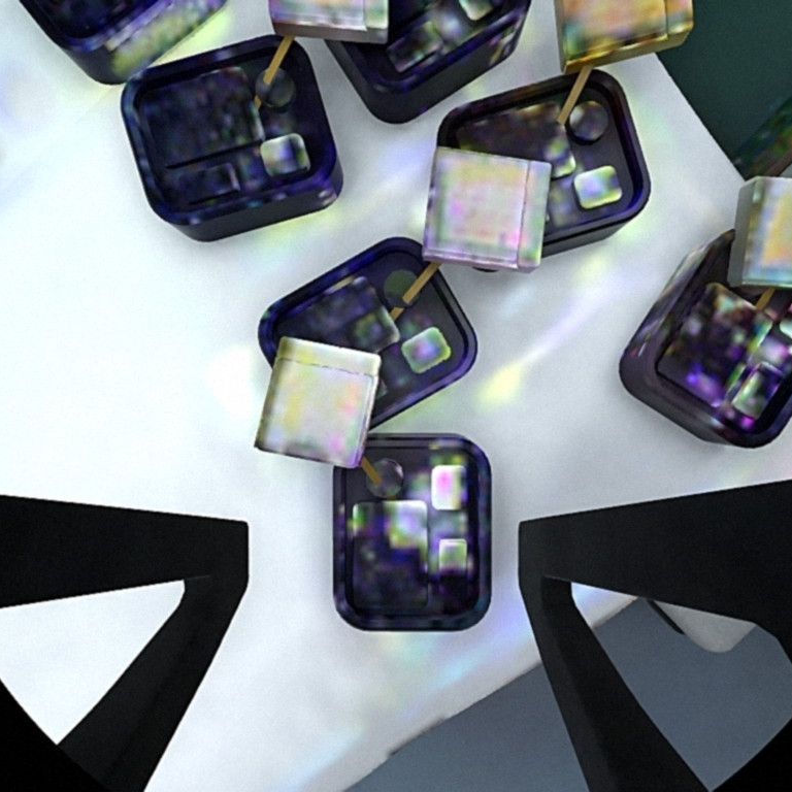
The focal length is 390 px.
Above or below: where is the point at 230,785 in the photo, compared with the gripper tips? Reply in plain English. The point at 230,785 appears below the gripper tips in the photo.
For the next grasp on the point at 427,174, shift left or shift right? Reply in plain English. Right, that's it.
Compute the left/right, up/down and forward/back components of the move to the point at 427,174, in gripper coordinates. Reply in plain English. It's 11 mm to the right, 97 mm up and 24 mm forward in the gripper's frame.
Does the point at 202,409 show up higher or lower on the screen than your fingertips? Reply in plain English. In the shot, the point at 202,409 appears higher than the fingertips.
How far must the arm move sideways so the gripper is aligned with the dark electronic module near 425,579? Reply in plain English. Close to 10 mm to the right.
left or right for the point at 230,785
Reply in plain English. That's left.
